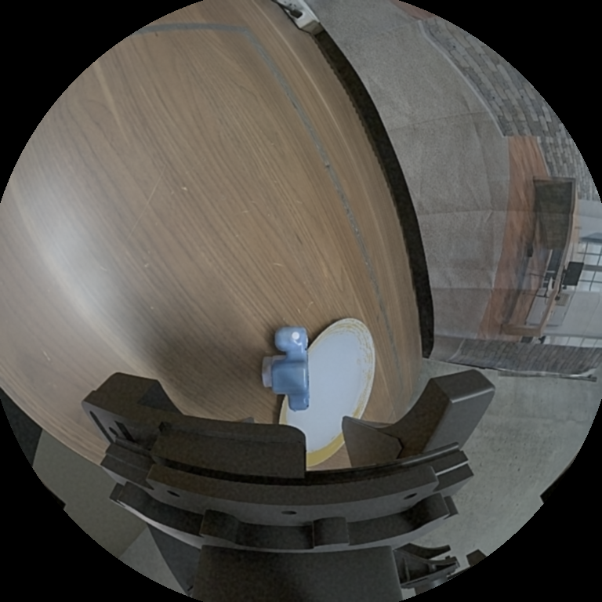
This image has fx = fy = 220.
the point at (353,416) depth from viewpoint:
393 mm
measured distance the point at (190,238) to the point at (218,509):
185 mm
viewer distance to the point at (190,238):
165 mm
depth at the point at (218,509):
23 mm
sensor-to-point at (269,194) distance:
221 mm
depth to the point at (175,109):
125 mm
